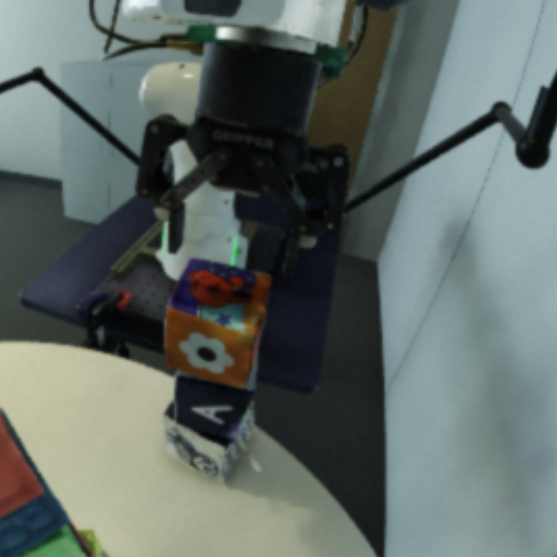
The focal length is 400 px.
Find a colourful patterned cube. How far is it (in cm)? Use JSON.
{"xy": [208, 327], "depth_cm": 30.9}
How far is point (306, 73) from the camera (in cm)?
21.2
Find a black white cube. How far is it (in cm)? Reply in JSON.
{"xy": [221, 452], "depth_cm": 39.4}
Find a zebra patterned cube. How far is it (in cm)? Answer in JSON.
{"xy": [202, 408], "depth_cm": 37.0}
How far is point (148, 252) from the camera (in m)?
0.79
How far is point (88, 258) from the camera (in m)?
0.80
